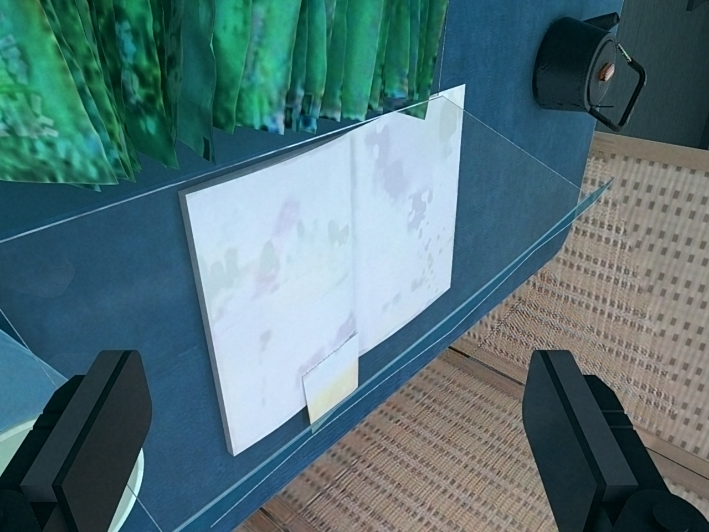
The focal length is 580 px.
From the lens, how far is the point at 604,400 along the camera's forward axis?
0.376 feet

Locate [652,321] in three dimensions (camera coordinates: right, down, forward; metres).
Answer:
(0.477, 0.088, 0.930)

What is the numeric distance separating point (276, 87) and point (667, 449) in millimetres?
970

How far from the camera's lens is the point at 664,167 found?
34.45 inches

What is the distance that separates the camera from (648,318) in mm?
933

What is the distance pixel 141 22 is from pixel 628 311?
36.87 inches

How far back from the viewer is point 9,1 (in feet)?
0.511

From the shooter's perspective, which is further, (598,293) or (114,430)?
(598,293)

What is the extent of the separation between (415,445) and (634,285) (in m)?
0.443

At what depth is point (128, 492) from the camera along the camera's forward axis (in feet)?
0.751

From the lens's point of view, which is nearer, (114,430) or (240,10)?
(114,430)

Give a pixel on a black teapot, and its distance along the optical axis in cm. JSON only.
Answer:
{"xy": [568, 39], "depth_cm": 58.3}

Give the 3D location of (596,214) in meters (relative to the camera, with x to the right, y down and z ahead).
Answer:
(0.396, -0.085, 0.950)

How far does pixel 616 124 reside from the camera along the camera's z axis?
2.087 ft

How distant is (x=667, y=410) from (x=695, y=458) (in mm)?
81

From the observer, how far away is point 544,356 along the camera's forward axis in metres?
0.120

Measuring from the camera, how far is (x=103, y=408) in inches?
4.26

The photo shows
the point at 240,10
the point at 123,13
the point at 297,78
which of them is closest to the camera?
the point at 123,13
